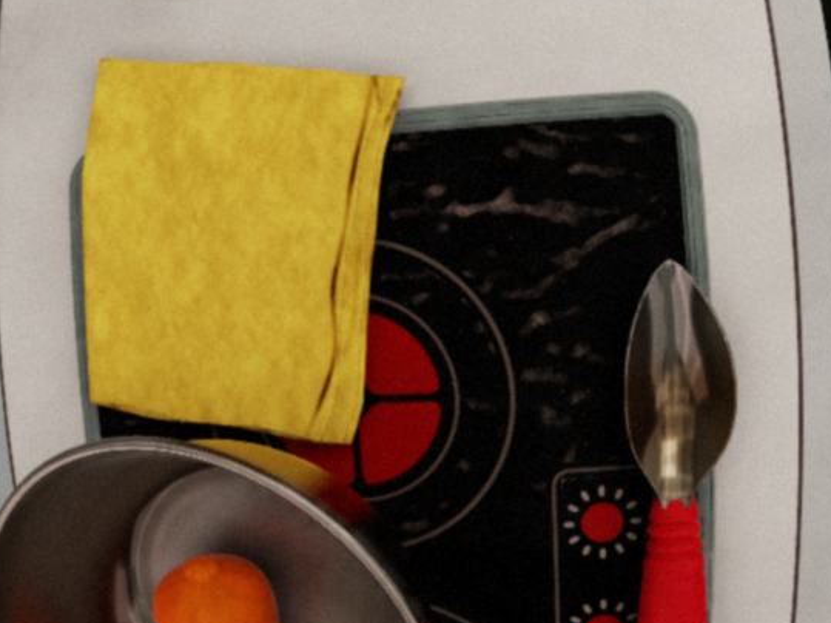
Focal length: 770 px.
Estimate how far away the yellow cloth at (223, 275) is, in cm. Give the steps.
True size ≈ 11.0 cm
Endpoints: (205, 423), (251, 64)
Apparent size = √((251 - 205)² + (423 - 64)²) = 362 px
Distance from the camera = focal length · true size / apparent size = 770 · 11.0 / 362 = 23.4 cm
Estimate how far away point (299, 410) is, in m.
0.216
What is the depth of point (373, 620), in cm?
18.8
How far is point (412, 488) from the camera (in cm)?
21.9
